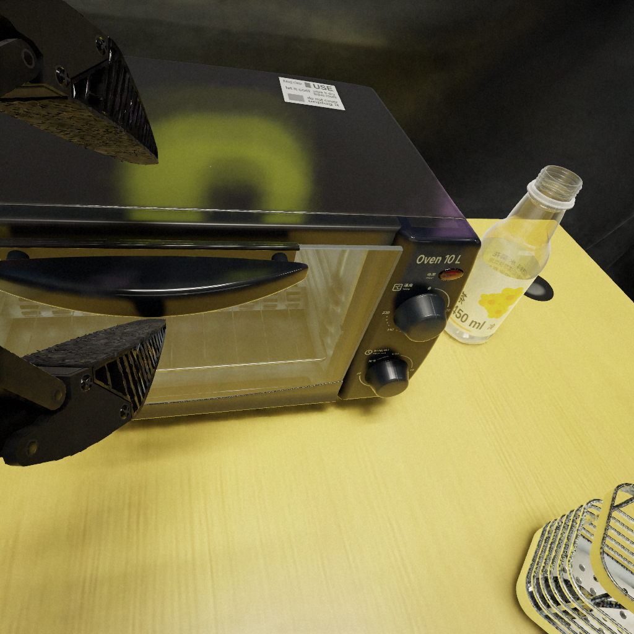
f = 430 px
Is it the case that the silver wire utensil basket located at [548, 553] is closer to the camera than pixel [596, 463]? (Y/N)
Y
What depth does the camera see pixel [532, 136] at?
747 mm
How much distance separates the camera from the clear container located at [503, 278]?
405 mm
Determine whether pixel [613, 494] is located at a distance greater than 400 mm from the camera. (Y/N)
N
